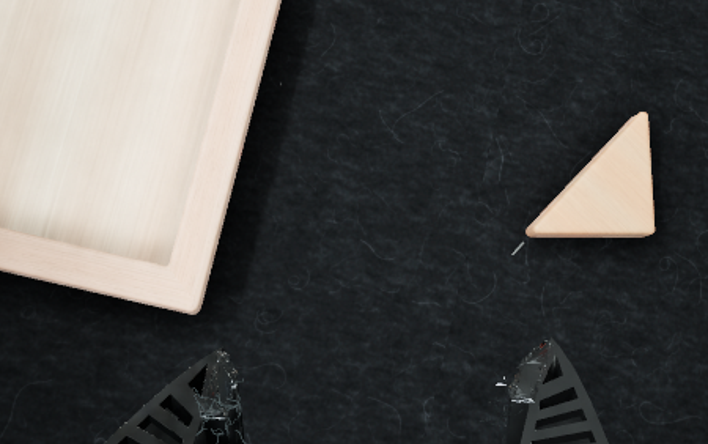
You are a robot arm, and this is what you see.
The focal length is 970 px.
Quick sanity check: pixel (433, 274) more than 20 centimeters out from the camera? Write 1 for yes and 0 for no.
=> 1
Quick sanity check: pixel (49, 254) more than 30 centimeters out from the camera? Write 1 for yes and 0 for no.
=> 0
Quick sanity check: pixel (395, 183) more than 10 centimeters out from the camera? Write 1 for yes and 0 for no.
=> 1
